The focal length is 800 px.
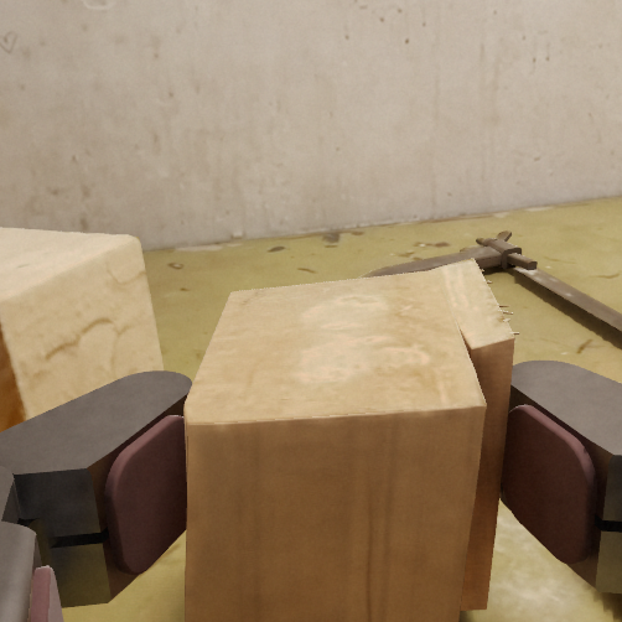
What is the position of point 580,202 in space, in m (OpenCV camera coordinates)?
(0.208, -0.083, 0.613)

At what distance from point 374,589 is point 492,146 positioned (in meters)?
0.47

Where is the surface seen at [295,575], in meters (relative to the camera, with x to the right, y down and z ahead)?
(-0.003, 0.057, 0.170)

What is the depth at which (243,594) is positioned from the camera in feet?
0.57

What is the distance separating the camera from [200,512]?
164 mm

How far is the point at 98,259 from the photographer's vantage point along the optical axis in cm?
30.3

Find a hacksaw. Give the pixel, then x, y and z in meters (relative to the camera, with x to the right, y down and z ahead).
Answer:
(494,252), at (0.111, -0.036, 0.482)

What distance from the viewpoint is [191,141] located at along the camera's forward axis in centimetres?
54.5

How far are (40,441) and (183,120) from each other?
1.323ft

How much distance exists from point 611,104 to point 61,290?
46.1 cm

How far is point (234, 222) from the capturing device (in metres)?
0.57

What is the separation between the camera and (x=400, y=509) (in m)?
0.16

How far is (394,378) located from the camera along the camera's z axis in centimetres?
16.4

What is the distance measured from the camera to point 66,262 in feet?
0.97

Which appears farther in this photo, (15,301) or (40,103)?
(40,103)

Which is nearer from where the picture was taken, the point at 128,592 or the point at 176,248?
the point at 128,592

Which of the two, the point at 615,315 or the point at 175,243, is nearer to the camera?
the point at 615,315

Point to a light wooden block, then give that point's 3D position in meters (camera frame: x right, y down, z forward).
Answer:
(389, 439), at (0.015, 0.025, 0.155)

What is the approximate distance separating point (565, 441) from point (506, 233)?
0.36m
